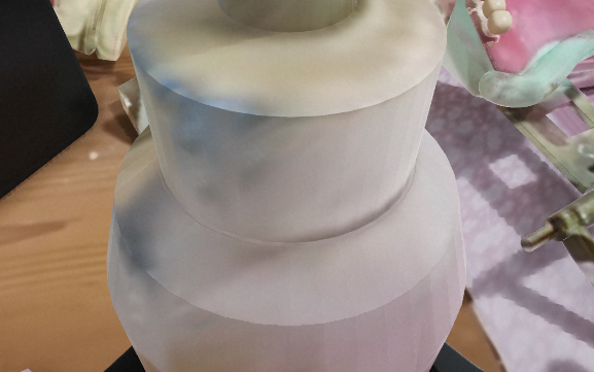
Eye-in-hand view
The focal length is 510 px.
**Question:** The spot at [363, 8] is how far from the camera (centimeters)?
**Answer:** around 4.2 cm

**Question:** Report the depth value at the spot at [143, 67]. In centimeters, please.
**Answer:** around 3.9 cm

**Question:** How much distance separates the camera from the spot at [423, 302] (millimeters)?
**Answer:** around 52 mm

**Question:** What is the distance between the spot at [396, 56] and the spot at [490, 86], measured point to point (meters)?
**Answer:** around 0.144 m

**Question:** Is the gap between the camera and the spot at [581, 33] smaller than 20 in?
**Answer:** yes

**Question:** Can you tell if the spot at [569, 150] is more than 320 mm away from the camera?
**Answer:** no

